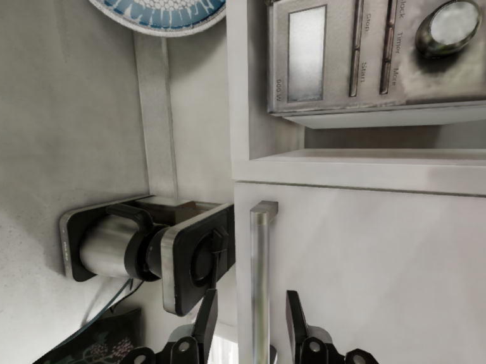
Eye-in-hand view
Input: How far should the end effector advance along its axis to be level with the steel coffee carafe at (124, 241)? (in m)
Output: About 0.304 meters, forward only.
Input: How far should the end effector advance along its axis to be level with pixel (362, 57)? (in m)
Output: About 0.040 meters, forward only.
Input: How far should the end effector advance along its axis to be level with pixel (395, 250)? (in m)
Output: About 0.019 meters, forward only.
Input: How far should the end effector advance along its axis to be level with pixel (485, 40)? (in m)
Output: About 0.016 meters, forward only.
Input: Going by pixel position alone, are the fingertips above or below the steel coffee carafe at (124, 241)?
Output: The fingertips appear below the steel coffee carafe at (124, 241) in the picture.
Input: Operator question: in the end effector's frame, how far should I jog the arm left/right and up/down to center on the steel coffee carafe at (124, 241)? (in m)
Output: To line the gripper up with the steel coffee carafe at (124, 241) in its own frame, it should move 0.287 meters to the left and 0.107 meters down.
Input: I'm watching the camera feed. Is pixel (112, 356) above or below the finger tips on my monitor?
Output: In the image, pixel (112, 356) is below the finger tips.
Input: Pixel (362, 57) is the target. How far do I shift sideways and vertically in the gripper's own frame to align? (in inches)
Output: In the tool frame, pointing the fingers straight at pixel (362, 57) calls for a shift of 3.3 inches to the right and 6.7 inches up.
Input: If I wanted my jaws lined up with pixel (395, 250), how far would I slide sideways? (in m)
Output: Probably 0.111 meters to the right.
